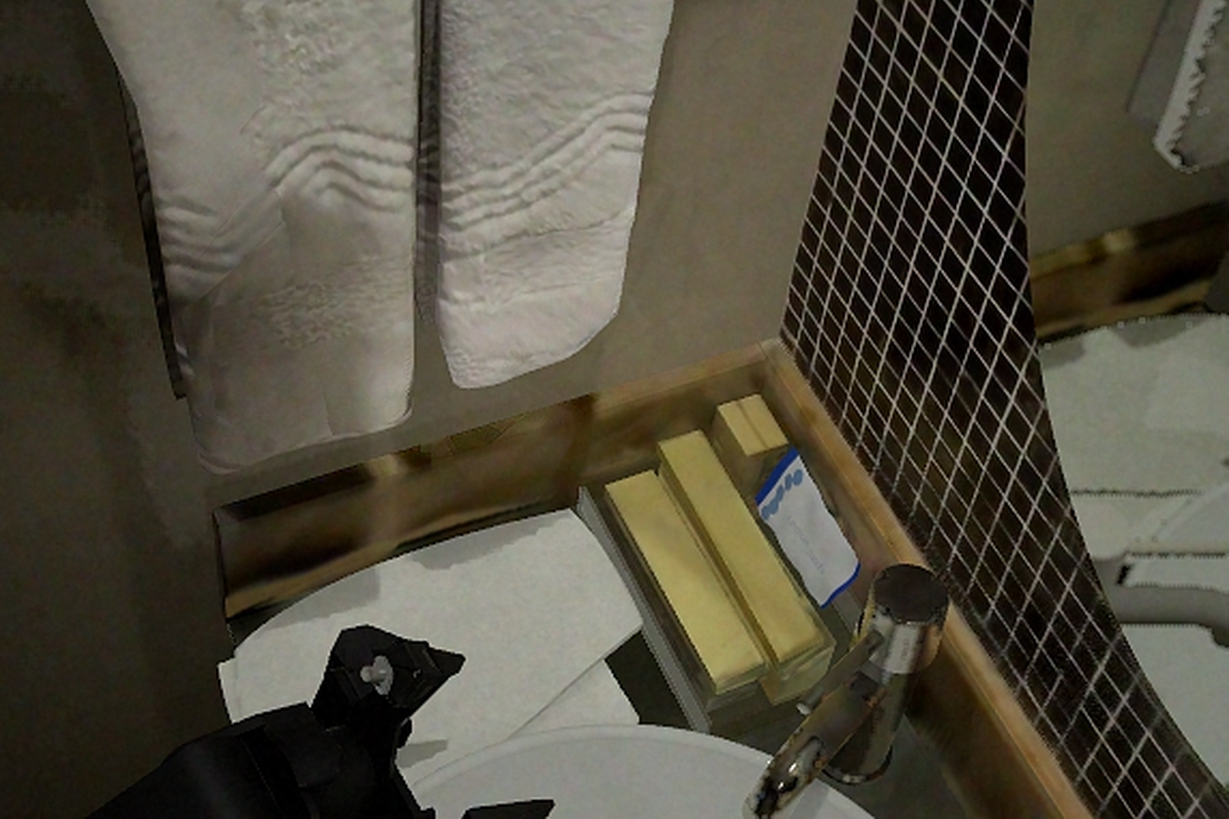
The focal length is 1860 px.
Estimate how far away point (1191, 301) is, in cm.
86.9
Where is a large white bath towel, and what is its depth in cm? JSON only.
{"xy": [286, 281], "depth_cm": 89.3}
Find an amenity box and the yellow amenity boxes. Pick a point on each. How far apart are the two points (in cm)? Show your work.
Amenity box: at (683, 453), depth ≈ 130.7 cm
Yellow amenity boxes: at (646, 537), depth ≈ 128.6 cm
Gap across the image ≈ 6.2 cm
Depth gap = 130.7 − 128.6 = 2.1 cm
Total distance = √(gap across the image² + depth gap²) = √(6.2² + 2.1²) = 6.5 cm
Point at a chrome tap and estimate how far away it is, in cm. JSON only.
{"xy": [914, 614], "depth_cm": 106.8}
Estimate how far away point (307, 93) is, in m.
0.817
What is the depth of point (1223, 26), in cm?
79.8
